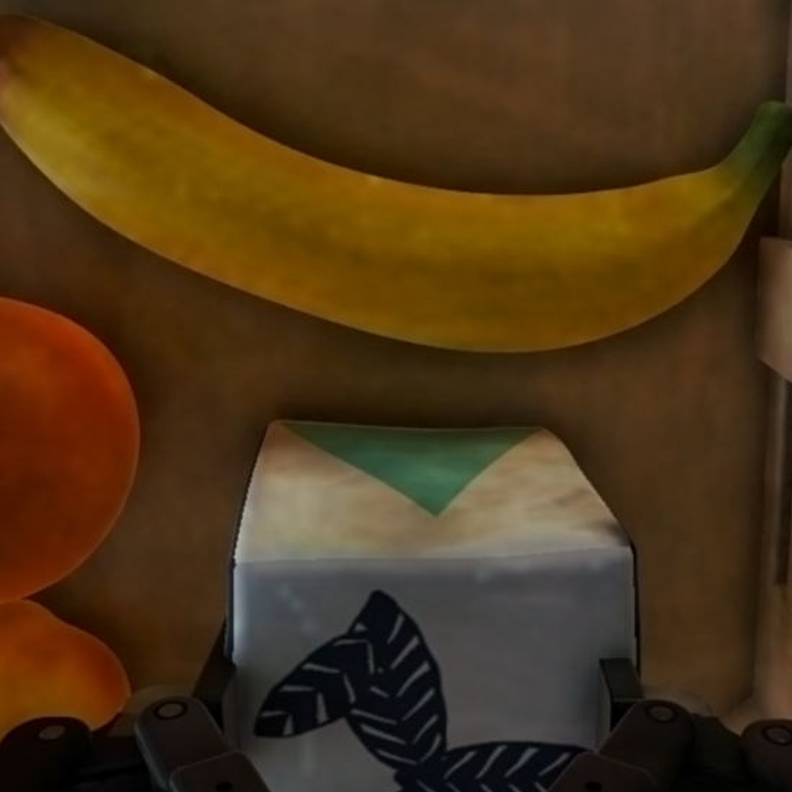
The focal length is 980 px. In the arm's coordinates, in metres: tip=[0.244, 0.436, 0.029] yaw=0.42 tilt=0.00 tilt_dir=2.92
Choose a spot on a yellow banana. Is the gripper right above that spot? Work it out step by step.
Yellow banana: pixel (195, 169)
Where the gripper would land: (428, 537)
Offset right in the image ~ -0.047 m
Offset up in the image ~ 0.100 m
Image right, in the arm's axes = (cos(yaw), sin(yaw)) = (cos(0.42), sin(0.42)) = (0.913, 0.408)
Image up, in the arm's axes = (-sin(yaw), cos(yaw)) = (-0.408, 0.913)
Move = offset right * image right + offset up * image up = -0.047 * (0.913, 0.408) + 0.100 * (-0.408, 0.913) = (-0.084, 0.072) m
New position = tip + move = (0.244, 0.436) + (-0.084, 0.072) = (0.160, 0.508) m
Distance to move = sqrt((-0.084)**2 + 0.072**2) = 0.111 m
Lined up (within 0.02 m)? 0.111 >= 0.02, so no
